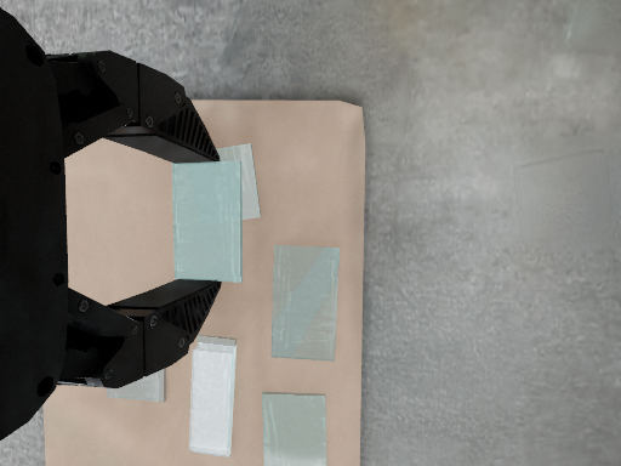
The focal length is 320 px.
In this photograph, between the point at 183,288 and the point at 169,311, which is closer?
the point at 169,311

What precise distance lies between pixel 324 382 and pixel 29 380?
0.602ft

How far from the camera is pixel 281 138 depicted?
21.3cm

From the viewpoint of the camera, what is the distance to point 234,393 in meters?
0.225

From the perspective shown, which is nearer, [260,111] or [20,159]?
[20,159]

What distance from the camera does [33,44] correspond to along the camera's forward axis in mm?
64

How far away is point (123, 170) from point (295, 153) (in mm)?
125

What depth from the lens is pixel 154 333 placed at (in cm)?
13.0

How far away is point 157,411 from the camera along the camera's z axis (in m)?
0.232

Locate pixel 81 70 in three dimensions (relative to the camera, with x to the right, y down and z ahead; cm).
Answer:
(-7.0, -5.0, 9.7)

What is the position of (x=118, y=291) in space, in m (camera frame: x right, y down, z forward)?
(-0.140, 0.043, 0.231)

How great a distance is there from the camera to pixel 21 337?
62 mm

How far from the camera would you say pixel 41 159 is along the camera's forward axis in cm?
6.6

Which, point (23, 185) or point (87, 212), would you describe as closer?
point (23, 185)

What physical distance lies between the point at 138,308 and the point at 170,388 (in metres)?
0.129

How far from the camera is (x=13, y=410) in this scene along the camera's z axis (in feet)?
0.198

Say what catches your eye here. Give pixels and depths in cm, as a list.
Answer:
- rectangular glass tile [198, 203]: 19.1 cm
